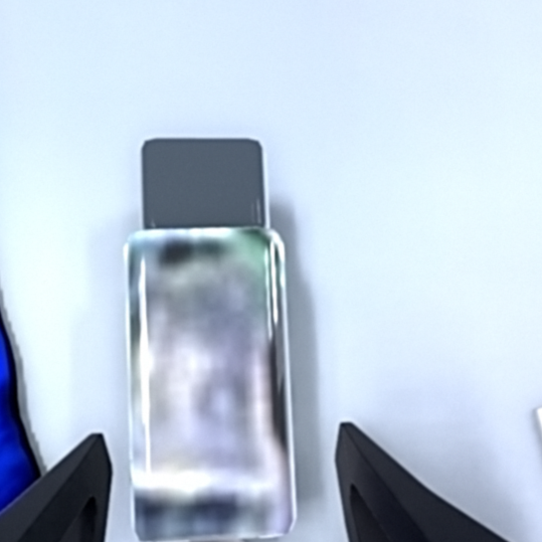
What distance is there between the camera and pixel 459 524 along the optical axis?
62 mm

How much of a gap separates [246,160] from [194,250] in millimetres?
27

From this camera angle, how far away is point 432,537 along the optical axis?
2.32 inches

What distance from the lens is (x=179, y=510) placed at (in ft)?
0.281

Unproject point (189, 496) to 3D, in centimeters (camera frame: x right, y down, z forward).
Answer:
(-1.8, 4.9, 8.7)

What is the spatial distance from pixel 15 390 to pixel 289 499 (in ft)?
0.290

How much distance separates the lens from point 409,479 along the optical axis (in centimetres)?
7.5

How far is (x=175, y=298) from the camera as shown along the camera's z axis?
0.324ft

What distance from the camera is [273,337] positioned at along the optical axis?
0.326ft

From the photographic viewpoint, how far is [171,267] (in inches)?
3.97

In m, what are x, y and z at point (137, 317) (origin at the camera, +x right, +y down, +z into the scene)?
(-0.030, 0.011, 0.098)

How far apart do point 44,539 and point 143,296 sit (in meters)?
0.052

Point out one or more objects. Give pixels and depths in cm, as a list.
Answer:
- bottle (237, 359): 9.6 cm

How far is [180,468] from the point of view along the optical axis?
0.289ft
